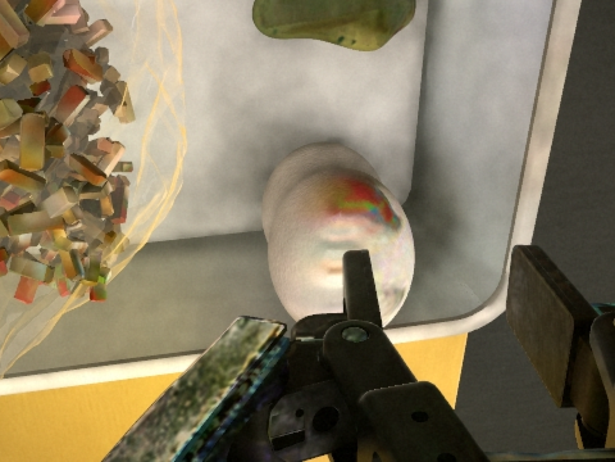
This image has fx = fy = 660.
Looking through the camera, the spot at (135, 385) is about 50.3 cm away.
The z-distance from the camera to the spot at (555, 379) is 13.8 cm.
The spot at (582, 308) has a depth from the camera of 13.1 cm.
